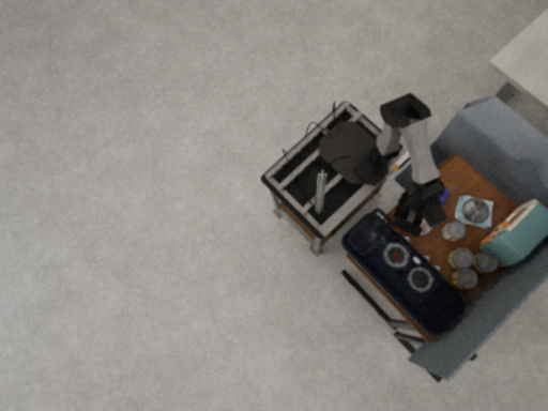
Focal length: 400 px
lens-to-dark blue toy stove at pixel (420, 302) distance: 136 cm
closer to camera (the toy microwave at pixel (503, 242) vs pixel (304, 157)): The toy microwave at pixel (503, 242)
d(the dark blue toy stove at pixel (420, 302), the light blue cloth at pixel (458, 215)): 36 cm
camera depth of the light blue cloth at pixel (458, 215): 147 cm
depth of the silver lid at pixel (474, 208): 146 cm
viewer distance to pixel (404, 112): 114 cm
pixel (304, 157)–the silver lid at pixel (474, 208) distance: 67 cm
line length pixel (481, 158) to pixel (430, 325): 70 cm
